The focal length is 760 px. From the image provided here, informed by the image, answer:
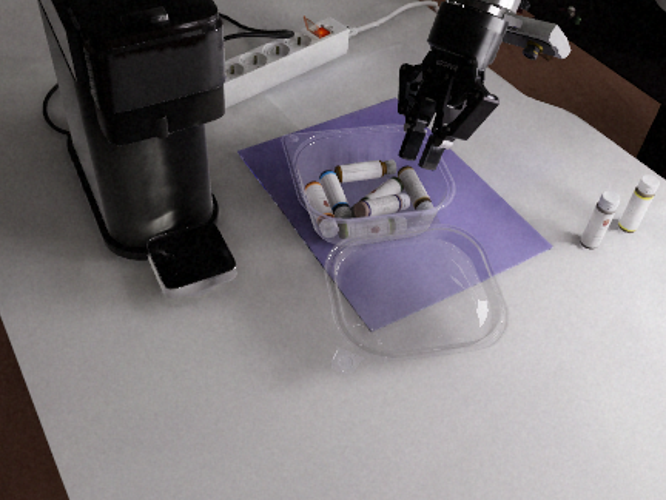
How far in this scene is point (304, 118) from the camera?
3.489 feet

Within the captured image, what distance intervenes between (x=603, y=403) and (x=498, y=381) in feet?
0.337

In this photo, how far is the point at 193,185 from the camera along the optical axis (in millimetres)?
829

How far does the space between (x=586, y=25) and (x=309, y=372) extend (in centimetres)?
80.4

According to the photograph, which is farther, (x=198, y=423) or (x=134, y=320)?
(x=134, y=320)

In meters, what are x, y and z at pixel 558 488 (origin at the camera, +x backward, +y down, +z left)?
(-0.729, 0.216, -0.204)

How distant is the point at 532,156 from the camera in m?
1.043

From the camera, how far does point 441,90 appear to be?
2.672 feet

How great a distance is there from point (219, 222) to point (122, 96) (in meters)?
0.279

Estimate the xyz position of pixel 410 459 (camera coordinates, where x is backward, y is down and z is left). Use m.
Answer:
(-0.734, 0.194, -0.071)

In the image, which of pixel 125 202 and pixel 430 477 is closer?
pixel 430 477

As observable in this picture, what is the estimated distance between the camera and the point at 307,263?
0.884 metres

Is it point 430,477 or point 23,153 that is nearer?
point 430,477

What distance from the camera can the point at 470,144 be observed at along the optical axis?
1.051 metres

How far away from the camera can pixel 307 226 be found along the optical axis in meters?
0.919

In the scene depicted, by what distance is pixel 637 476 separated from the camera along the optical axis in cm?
74.4

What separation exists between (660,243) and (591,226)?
0.340 feet
